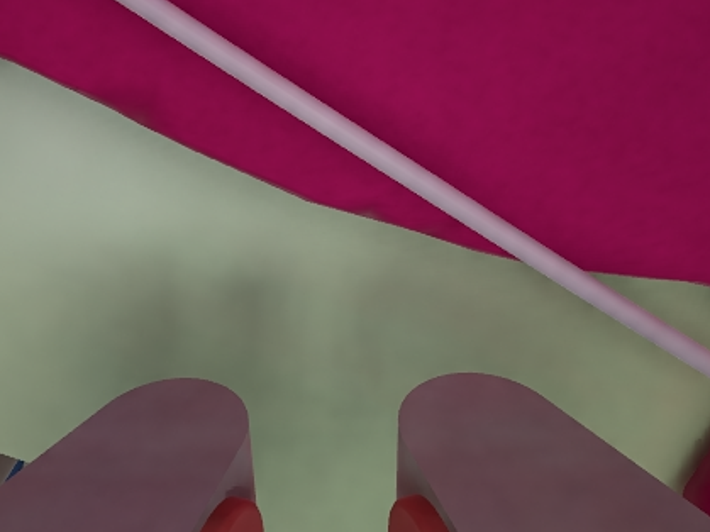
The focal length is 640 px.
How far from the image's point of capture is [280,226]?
142 millimetres

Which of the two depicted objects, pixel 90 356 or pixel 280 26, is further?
pixel 90 356

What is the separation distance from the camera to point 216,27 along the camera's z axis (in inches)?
3.88

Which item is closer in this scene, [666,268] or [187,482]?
[187,482]

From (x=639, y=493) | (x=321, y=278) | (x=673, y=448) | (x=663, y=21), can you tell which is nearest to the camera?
(x=639, y=493)

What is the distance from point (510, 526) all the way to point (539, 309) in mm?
92

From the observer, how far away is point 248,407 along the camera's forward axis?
172mm

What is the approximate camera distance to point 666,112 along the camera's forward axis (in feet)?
0.330

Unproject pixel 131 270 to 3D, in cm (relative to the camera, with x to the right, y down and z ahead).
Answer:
(-5.3, 0.1, 15.0)

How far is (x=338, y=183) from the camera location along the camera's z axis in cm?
11.4

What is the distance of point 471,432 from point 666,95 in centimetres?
6.2

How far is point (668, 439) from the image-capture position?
0.169 metres

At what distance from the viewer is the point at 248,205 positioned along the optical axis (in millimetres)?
139

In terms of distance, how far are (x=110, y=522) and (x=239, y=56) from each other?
0.065 m

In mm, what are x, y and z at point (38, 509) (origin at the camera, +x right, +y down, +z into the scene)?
(-32, 24, 65)

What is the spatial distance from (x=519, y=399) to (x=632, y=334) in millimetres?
85

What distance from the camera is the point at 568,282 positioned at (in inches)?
4.38

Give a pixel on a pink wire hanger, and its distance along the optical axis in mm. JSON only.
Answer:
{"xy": [166, 17], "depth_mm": 91}
